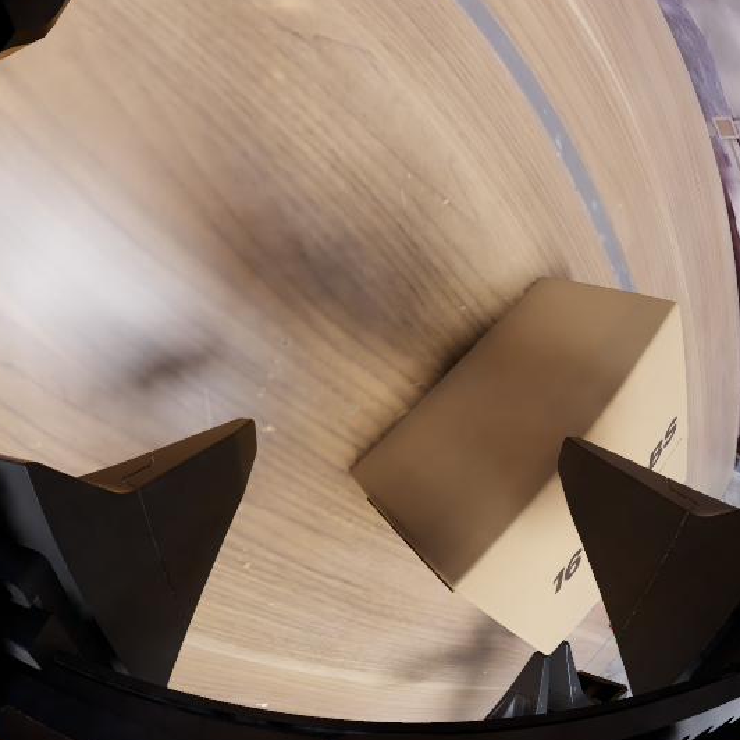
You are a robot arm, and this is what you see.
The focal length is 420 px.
| deeper of pixel <497, 648> and pixel <196, 284> | pixel <497, 648> |
| pixel <230, 590> distance from viewpoint | 18.2 centimeters |
| range offset pixel <372, 223> behind pixel <73, 424> | 3.7 centimeters |
| pixel <536, 351> depth value | 17.9 centimeters |
| estimated depth of pixel <565, 423> | 14.2 centimeters |
